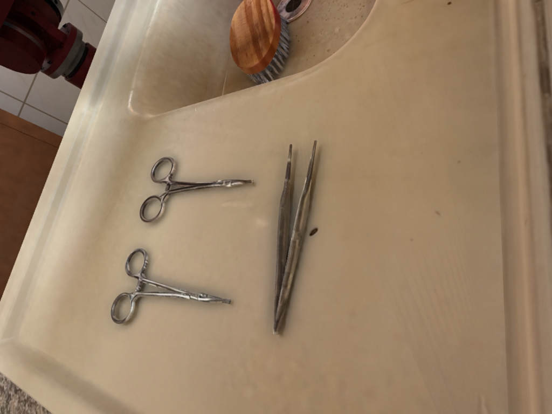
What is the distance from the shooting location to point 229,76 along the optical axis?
455 millimetres

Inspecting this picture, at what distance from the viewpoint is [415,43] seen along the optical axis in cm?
19.1

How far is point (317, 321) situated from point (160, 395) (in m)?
0.127

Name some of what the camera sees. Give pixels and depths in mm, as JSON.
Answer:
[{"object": "silver tweezers", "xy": [302, 212], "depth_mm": 187}, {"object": "wooden scrub brush", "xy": [255, 51], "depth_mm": 379}, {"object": "silver ring handled forceps", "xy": [201, 297], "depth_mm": 214}]

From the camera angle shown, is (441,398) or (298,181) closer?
(441,398)

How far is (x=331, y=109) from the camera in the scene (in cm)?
21.0

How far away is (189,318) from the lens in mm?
220

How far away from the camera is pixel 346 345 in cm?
15.8

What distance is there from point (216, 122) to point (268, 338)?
183mm

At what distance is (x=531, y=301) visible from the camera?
0.349 ft

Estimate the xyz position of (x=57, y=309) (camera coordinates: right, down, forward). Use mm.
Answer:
(-222, 105, 319)

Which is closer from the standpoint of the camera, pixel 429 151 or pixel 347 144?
pixel 429 151

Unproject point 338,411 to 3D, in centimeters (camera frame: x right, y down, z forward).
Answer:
(3.0, 9.8, 15.0)

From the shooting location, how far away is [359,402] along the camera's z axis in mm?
147

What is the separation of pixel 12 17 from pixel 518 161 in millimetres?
829

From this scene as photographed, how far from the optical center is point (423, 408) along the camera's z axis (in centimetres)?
13.3

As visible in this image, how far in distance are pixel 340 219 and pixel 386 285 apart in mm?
45
